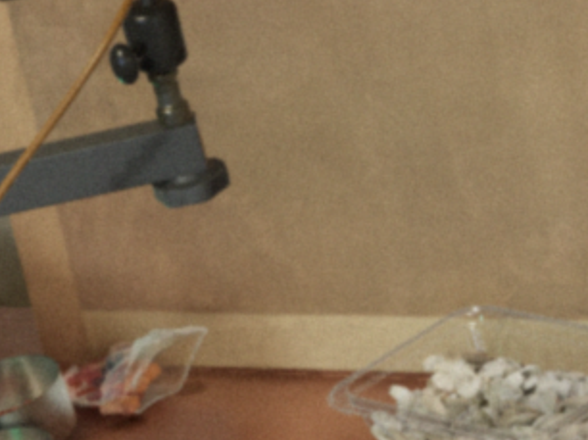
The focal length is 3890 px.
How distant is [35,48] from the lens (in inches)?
103.49

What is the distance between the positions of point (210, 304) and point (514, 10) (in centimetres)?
34.7

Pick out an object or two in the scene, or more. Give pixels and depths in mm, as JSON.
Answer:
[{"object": "crumpled clear plastic bag", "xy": [148, 379], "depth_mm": 2590}]

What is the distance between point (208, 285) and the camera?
2.626 m

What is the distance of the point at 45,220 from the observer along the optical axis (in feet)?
8.802

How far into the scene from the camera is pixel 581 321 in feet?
8.114

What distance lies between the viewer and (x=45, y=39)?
262.1 centimetres

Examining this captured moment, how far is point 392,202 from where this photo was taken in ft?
8.256

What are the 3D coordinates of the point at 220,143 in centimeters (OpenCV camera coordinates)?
(-4.9, -5.1, 257.4)

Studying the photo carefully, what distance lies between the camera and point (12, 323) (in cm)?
281.4

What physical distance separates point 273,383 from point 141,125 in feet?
2.687

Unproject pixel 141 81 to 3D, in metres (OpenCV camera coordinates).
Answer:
(-0.102, -0.092, 2.590)

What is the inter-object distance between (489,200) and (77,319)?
365mm

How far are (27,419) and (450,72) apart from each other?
1.222 feet

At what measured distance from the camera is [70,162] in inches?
70.94
